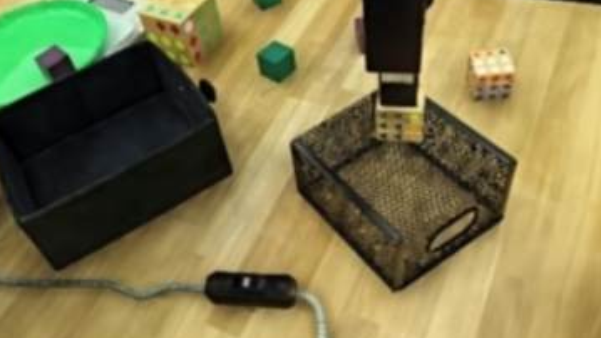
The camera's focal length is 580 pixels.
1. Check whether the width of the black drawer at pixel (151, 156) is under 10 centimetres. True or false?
false
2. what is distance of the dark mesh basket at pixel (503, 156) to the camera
36.4 centimetres
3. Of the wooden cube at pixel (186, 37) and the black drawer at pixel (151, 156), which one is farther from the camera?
the wooden cube
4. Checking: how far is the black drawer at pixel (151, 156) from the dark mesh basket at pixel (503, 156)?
23.7 centimetres
